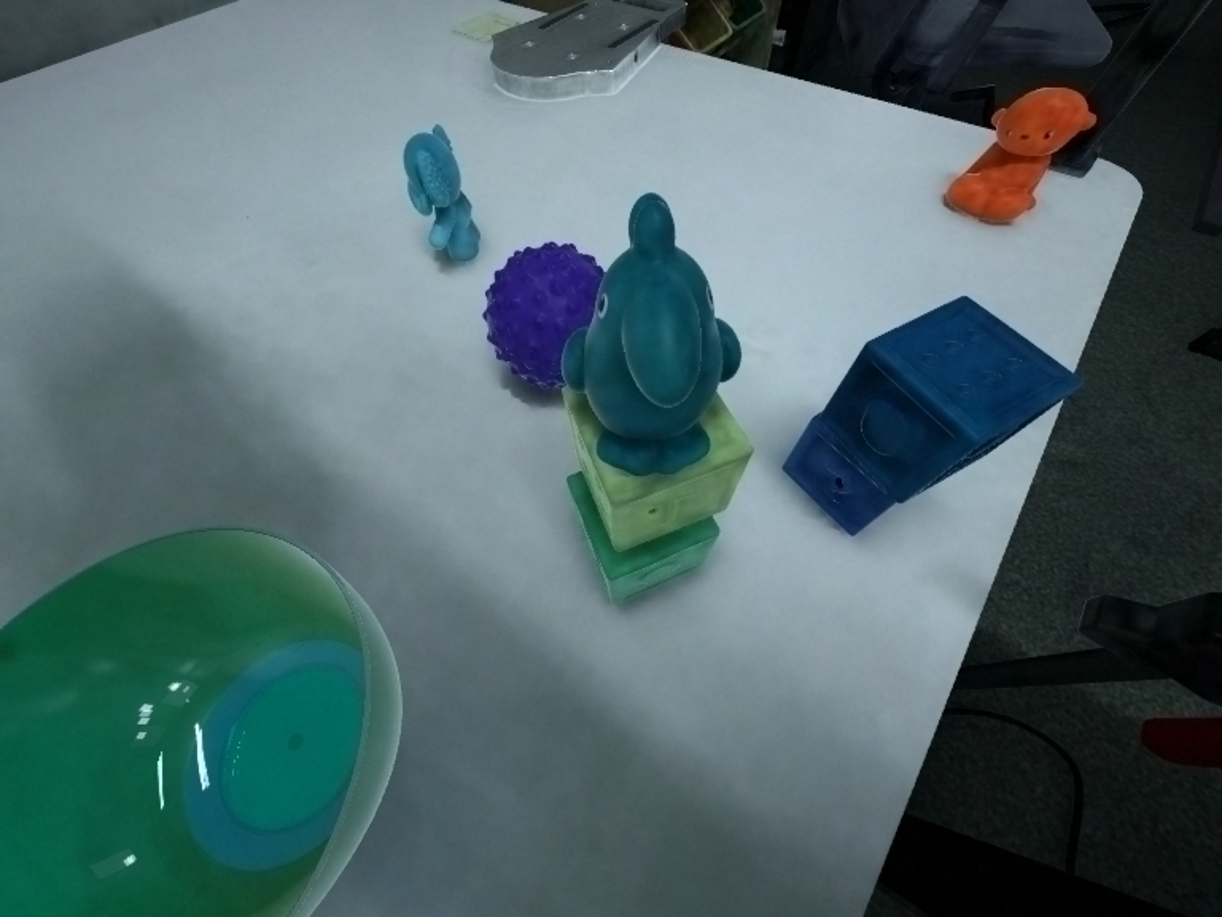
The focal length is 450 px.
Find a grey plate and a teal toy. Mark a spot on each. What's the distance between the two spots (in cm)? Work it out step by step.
Grey plate: at (560, 61), depth ≈ 51.6 cm
Teal toy: at (661, 311), depth ≈ 9.8 cm
Gap in the image plane ≈ 43.1 cm
Depth gap = 51.6 - 9.8 = 41.8 cm
Total distance = √(gap in the image plane² + depth gap²) = √(43.1² + 41.8²) = 60.0 cm
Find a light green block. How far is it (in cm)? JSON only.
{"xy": [677, 507], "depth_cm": 17.3}
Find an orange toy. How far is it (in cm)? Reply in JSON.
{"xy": [974, 195], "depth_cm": 36.9}
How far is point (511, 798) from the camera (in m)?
0.196
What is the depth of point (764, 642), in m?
0.223
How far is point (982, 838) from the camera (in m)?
0.663
